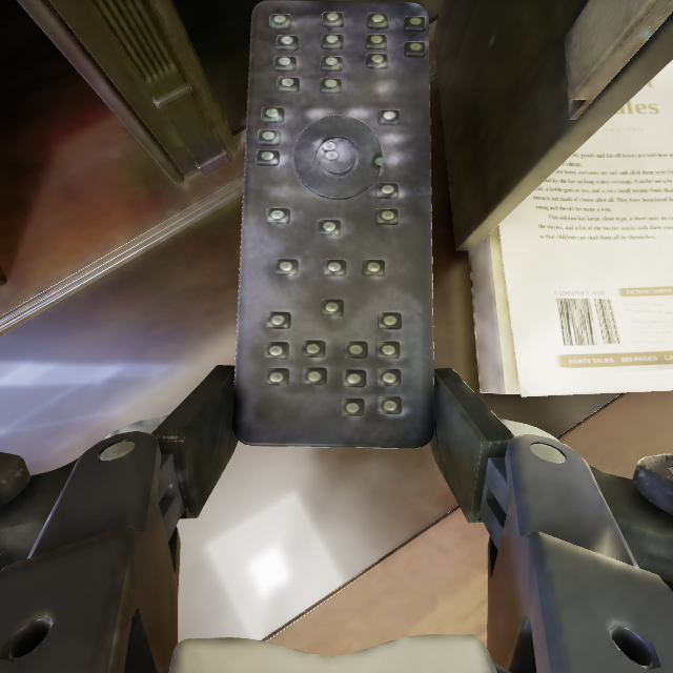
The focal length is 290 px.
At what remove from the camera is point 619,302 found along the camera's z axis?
0.148 metres

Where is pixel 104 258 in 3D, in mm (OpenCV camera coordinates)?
(-138, -47, 175)

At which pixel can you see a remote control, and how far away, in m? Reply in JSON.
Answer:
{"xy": [330, 146], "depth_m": 0.089}

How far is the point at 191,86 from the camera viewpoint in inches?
5.43

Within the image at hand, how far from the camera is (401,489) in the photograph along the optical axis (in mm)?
161

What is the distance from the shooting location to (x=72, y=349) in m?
0.173

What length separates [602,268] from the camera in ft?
0.493

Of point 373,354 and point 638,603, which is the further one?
point 373,354

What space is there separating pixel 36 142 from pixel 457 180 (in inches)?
10.19

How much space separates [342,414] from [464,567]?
0.476ft

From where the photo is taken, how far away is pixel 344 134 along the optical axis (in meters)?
0.090

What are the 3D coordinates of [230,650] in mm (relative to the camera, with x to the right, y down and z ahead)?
(-10, 29, 28)

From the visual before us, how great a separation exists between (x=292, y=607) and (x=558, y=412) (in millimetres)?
178

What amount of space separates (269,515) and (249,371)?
4.59 inches

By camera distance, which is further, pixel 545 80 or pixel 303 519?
pixel 303 519

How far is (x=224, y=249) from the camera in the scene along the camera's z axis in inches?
7.07

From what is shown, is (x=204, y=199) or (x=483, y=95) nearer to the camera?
(x=483, y=95)

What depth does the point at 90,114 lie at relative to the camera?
18.7 centimetres
